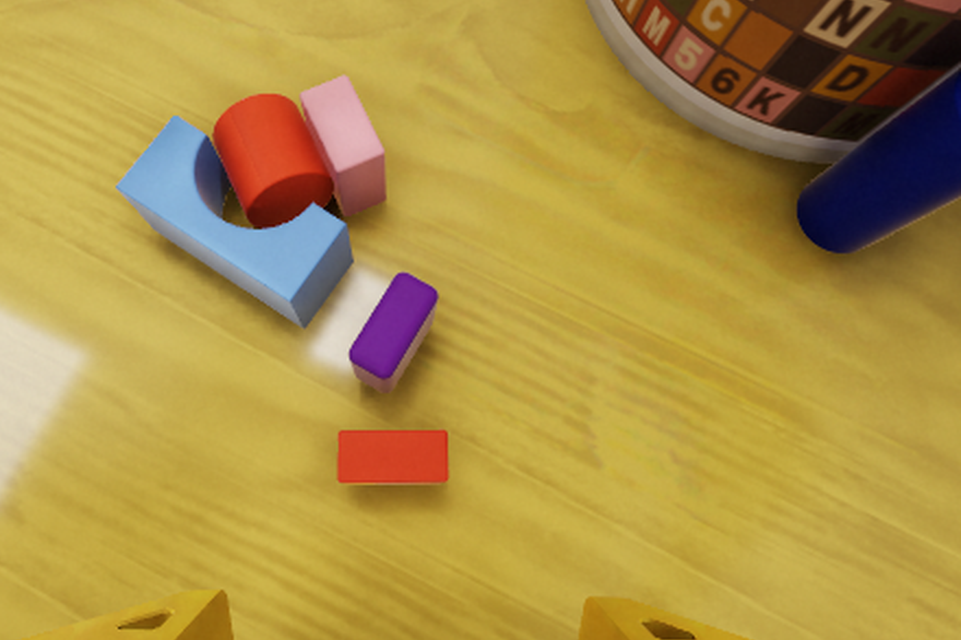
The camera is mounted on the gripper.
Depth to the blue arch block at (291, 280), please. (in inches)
6

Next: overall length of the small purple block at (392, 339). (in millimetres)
35

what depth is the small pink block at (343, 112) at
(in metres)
0.17

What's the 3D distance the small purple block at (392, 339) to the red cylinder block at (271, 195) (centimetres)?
6

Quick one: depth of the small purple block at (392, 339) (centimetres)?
16

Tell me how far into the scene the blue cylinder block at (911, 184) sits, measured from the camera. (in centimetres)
16

